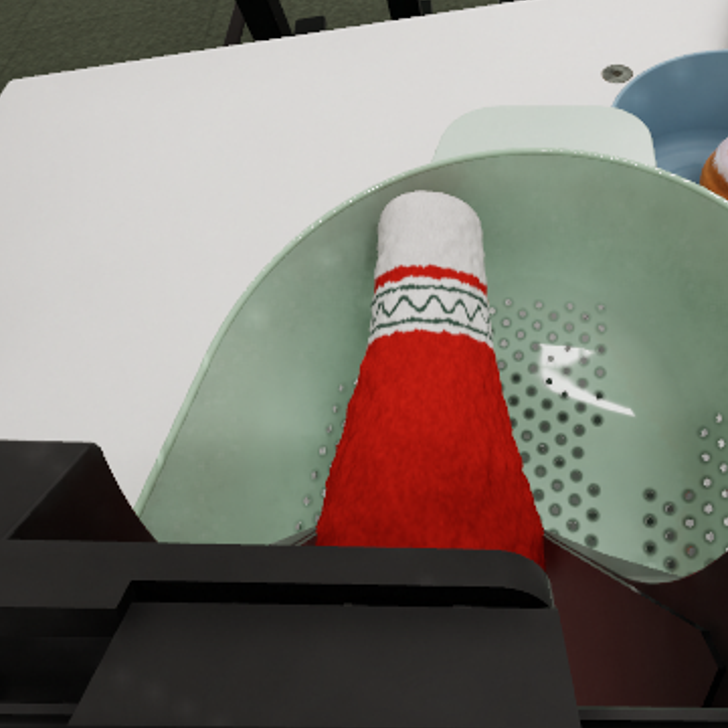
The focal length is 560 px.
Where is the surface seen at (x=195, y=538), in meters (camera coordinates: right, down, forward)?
(-0.044, 0.046, 0.178)

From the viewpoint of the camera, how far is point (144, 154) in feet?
1.275

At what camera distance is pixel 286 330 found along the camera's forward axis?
0.200m

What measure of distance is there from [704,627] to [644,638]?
1.8cm

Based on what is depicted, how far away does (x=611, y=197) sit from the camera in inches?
7.00

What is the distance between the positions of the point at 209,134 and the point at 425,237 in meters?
0.274

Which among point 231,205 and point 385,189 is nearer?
point 385,189

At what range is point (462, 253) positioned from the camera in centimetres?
16.9

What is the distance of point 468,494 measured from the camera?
0.449 ft

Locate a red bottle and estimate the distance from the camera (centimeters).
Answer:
(401, 411), 14.6 centimeters

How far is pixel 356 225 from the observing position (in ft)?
0.639

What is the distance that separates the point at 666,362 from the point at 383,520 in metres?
0.137

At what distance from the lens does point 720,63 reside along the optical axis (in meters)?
0.232

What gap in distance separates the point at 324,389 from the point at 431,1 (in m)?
1.540

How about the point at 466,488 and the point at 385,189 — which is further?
the point at 385,189

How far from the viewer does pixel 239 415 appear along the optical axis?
18.9 centimetres

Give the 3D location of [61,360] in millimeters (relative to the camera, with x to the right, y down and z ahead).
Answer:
(-150, -8, 322)

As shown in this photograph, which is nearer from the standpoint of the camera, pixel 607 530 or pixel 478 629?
pixel 478 629
